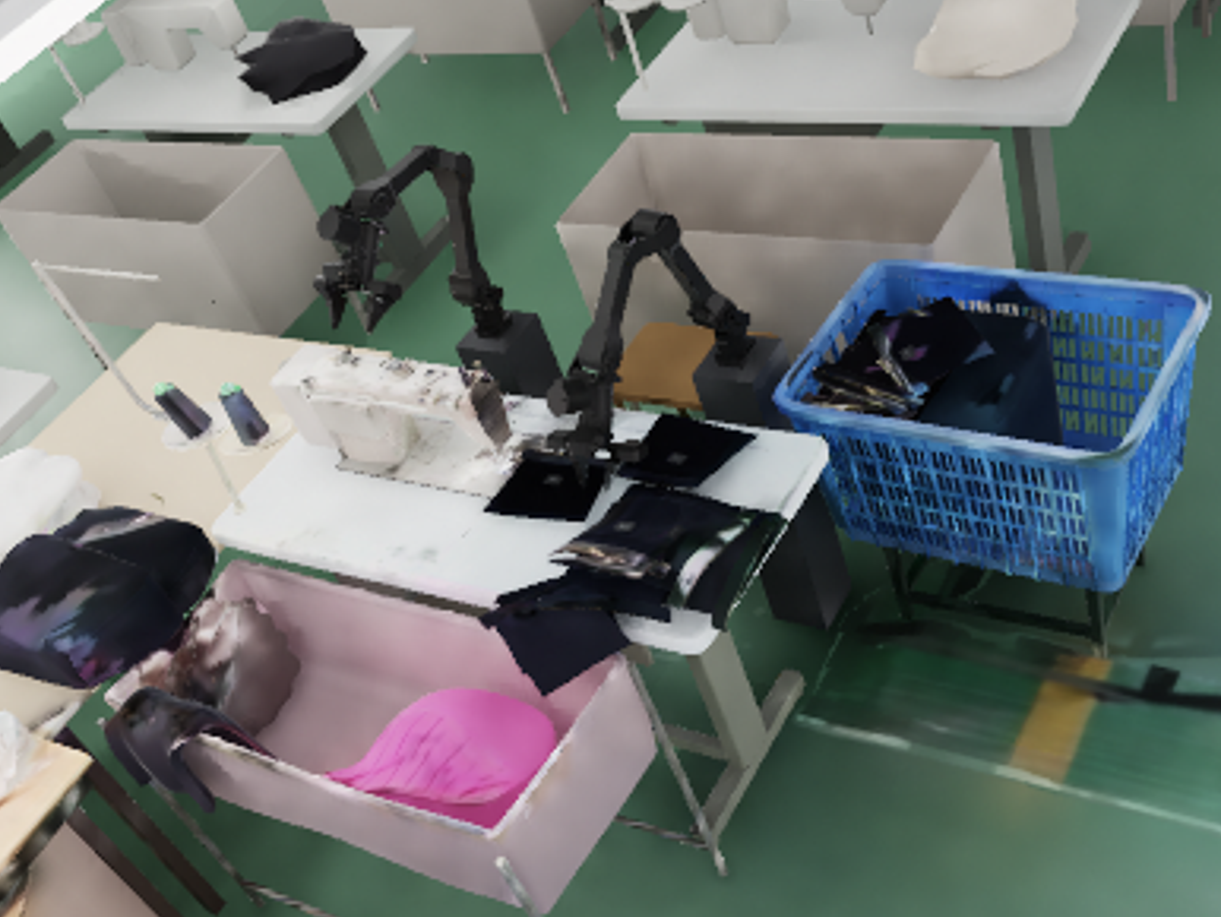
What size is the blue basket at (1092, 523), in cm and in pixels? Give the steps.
Actual size ≈ 77.7 cm
Edge pixels: (787, 376), (1182, 446)
Apparent size = √((1182 − 787)² + (446 − 376)²) = 401 px
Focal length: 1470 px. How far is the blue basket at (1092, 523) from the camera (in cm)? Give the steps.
Distance = focal length × actual size ÷ apparent size = 1470 × 77.7 ÷ 401 = 284.8 cm
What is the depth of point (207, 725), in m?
2.717
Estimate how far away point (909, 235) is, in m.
3.590
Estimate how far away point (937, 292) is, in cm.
303.8
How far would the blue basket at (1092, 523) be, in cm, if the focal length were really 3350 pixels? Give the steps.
Distance = focal length × actual size ÷ apparent size = 3350 × 77.7 ÷ 401 = 649.1 cm
